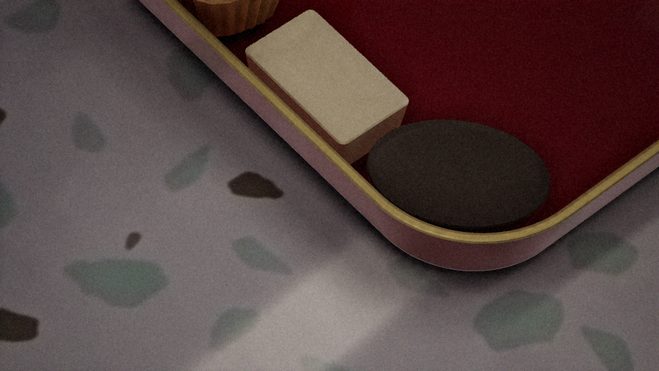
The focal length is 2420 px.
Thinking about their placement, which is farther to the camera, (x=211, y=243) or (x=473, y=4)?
(x=473, y=4)

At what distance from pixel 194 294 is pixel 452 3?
0.101 meters

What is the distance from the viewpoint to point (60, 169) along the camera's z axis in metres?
0.549

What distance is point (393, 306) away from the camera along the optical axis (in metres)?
0.530

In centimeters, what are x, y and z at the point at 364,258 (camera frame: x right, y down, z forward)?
(0.8, 1.6, 53.7)

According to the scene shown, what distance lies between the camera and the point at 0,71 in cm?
56.4

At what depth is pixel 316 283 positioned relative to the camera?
533 mm

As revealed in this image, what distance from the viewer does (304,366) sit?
52.0cm

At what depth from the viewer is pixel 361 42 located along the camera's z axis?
56.9 cm

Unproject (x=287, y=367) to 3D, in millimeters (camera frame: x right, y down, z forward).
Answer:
(-9, 39, 520)

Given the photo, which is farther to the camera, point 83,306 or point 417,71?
point 417,71

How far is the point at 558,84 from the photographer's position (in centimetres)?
56.4

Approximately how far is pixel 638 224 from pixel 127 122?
0.119m

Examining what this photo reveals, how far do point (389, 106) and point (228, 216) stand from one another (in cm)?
4.4

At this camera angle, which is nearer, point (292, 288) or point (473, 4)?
point (292, 288)

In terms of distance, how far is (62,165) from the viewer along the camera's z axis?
549 mm

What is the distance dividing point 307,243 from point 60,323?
0.191ft

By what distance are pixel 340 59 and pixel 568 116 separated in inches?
2.15

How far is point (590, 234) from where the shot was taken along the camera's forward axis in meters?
0.544

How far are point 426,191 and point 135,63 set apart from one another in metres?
0.083

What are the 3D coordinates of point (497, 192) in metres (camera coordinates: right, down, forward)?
(0.037, 0.002, 0.529)
